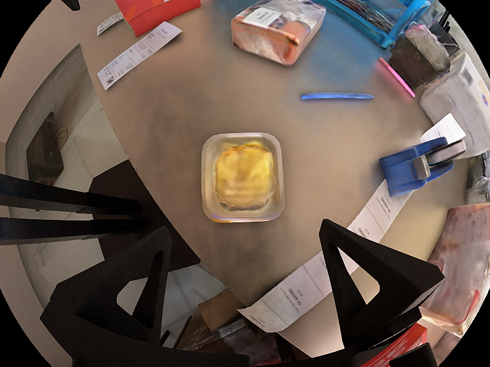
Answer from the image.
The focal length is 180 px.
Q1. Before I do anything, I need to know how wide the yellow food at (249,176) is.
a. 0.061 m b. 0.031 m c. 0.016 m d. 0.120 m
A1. a. 0.061 m

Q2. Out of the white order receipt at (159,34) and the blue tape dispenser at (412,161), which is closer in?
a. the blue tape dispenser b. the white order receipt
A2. a. the blue tape dispenser

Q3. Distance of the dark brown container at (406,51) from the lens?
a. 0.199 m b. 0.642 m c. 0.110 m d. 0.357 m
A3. a. 0.199 m

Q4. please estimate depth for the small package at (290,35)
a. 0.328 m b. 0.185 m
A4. b. 0.185 m

